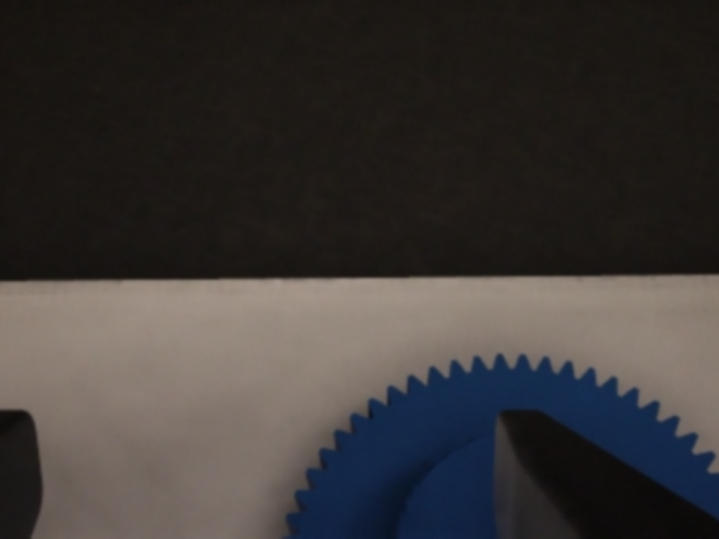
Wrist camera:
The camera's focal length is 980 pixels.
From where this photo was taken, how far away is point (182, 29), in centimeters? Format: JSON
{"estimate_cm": 19.0}
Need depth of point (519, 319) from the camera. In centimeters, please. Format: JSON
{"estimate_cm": 15.0}
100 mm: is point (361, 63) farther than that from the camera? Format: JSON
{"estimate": true}
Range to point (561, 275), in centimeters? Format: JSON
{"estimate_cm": 16.1}
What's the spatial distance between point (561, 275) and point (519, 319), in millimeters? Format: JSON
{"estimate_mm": 16}
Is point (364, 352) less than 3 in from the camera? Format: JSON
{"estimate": false}
